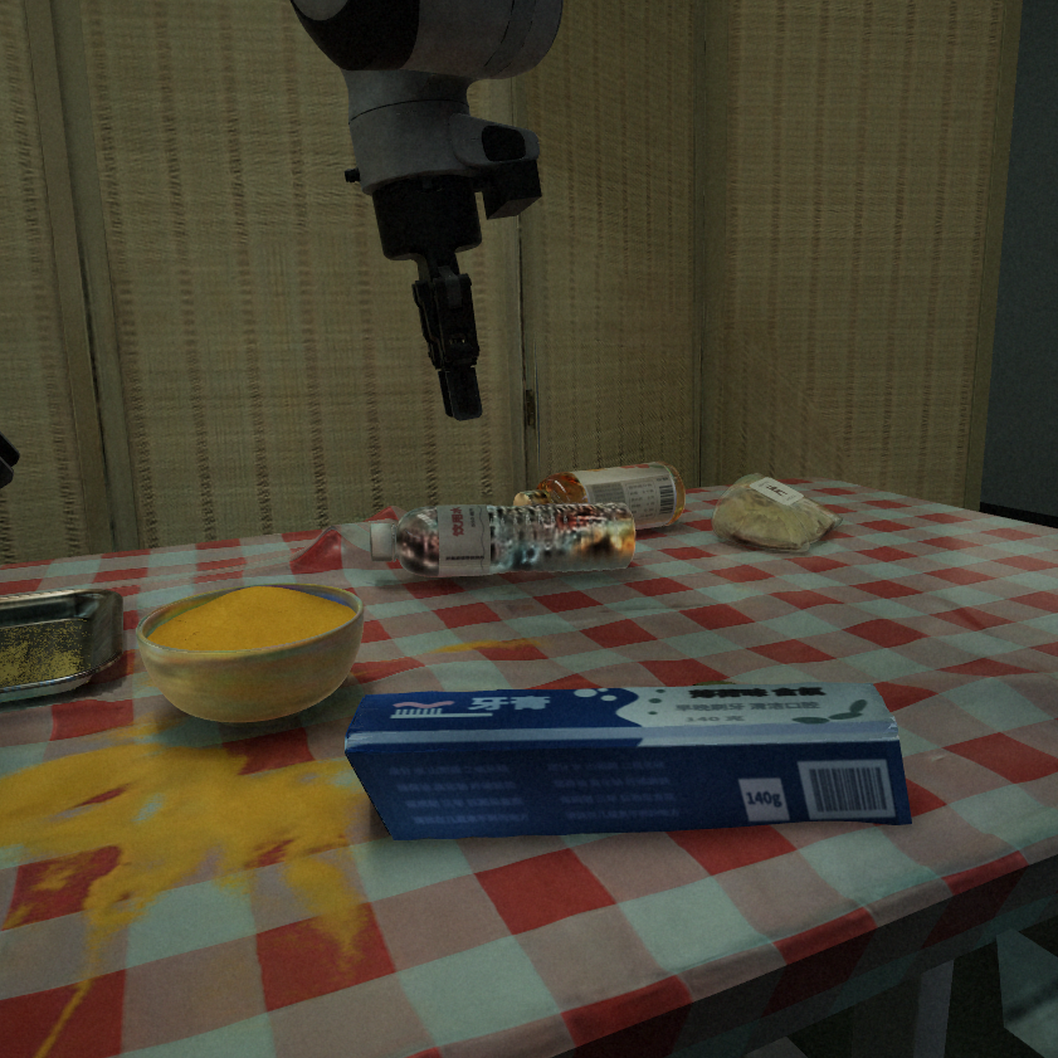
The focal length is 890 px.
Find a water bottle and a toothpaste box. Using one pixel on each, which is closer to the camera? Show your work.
Water bottle: pixel (442, 551), depth ≈ 68.4 cm
Toothpaste box: pixel (653, 759), depth ≈ 35.1 cm
Compare the depths: 35.1 < 68.4
Closer to the camera: toothpaste box
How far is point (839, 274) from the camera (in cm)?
141.7
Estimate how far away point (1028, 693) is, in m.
0.477
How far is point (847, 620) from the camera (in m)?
0.611
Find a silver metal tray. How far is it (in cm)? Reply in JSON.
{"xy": [8, 645], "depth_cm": 57.6}
